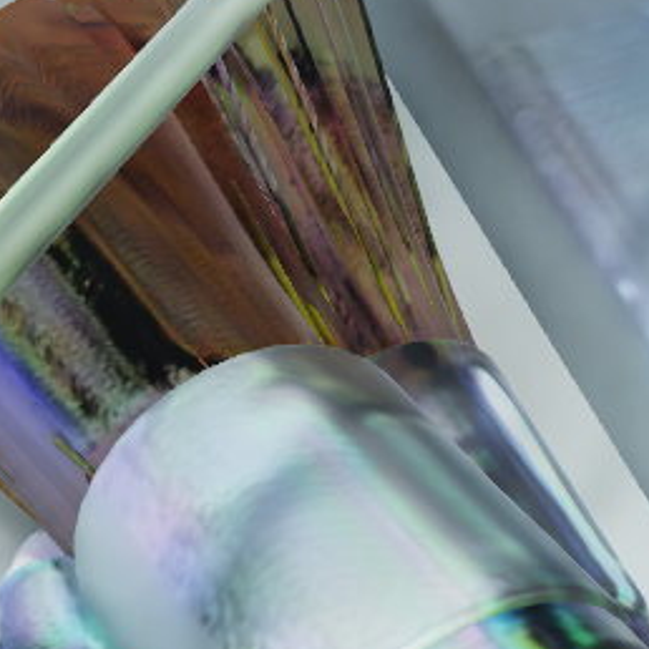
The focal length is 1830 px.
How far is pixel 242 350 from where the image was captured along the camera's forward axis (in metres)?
0.299

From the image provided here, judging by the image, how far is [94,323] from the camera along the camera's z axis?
0.313 metres

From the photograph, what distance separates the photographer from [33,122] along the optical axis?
36.2 cm

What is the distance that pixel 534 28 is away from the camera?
0.405 m

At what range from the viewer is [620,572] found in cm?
32.2

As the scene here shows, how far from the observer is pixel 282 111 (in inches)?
15.41

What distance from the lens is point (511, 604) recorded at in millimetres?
247

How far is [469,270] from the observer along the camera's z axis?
42.3 cm

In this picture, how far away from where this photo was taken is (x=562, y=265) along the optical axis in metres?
0.384

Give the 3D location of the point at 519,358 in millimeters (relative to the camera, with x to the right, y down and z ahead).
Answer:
(43, 7, 404)
